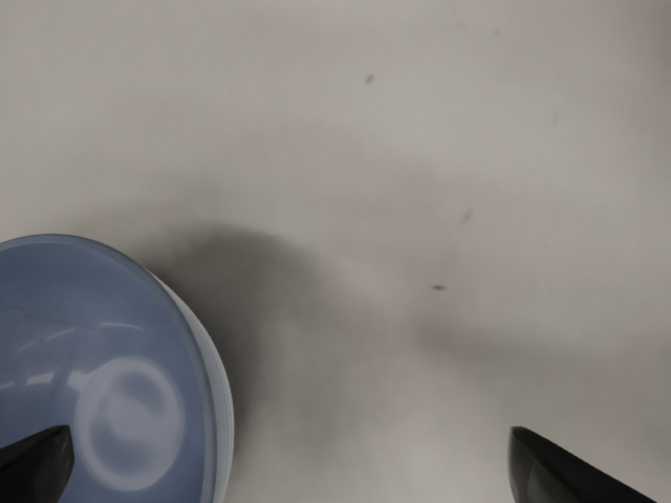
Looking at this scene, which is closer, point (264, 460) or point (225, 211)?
point (264, 460)

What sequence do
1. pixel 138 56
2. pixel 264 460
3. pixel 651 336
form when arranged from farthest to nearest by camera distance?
pixel 138 56 > pixel 264 460 > pixel 651 336

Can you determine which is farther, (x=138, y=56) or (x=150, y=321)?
(x=138, y=56)

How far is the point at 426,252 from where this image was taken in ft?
0.582

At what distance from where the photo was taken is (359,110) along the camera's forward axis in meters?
0.196

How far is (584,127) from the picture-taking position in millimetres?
172

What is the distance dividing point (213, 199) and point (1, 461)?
14.2 cm

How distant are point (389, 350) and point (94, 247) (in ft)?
0.357

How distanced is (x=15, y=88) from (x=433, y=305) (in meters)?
0.249

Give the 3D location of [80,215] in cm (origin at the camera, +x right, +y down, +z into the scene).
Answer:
(-12.4, -1.8, 22.0)

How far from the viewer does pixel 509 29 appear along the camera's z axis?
18.7cm

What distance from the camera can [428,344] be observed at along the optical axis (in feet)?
0.560

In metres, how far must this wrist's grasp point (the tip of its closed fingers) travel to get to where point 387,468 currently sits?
0.088

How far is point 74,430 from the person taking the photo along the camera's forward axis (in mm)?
191

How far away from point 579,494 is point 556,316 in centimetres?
10.7

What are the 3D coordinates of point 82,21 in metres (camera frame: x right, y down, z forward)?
(-0.137, -0.124, 0.244)

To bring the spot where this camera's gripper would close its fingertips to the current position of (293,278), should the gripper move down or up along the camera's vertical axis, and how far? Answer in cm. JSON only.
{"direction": "up", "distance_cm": 2.9}

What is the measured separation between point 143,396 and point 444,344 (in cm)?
12.4

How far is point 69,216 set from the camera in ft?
0.726

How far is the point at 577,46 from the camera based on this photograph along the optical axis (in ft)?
0.587

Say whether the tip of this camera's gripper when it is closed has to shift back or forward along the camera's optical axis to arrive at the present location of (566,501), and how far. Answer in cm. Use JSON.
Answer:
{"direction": "back", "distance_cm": 2.5}

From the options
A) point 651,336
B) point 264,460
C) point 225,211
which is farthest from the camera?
point 225,211

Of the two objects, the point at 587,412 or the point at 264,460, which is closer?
the point at 587,412

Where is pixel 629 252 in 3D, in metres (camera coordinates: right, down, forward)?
(0.104, 0.000, 0.161)

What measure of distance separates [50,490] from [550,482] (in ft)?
0.289

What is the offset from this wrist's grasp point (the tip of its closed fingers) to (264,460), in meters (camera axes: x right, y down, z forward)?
(-0.018, 0.041, 0.084)

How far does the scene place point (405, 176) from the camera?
7.29 inches
